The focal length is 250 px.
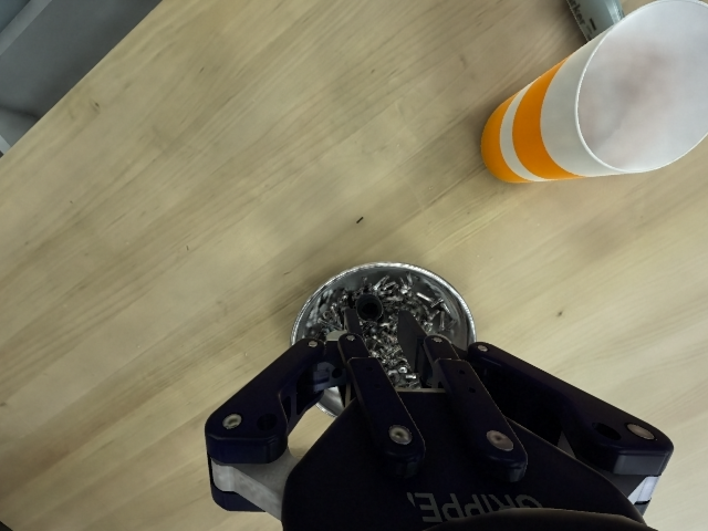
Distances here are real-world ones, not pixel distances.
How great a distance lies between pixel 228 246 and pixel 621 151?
0.921 ft

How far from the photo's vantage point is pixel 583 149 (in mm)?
134

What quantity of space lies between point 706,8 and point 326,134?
0.189 m

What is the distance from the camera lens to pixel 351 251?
21.8 centimetres

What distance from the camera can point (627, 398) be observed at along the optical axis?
279 mm

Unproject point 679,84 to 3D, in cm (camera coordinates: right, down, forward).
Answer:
(16.8, -9.5, 14.8)

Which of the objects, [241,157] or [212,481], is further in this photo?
[241,157]

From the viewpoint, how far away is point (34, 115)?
267mm

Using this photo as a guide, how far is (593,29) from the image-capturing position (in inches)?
7.36

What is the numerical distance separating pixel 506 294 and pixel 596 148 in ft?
0.401

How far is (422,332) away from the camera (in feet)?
0.449

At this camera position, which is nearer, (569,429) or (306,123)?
(569,429)

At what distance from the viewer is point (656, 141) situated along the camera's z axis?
0.155 m

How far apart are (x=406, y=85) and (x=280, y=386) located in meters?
0.219

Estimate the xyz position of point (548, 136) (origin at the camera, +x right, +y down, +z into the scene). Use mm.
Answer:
(103, -70, 147)

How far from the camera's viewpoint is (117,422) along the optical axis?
0.234 meters

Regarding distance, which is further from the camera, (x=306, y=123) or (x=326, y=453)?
(x=306, y=123)
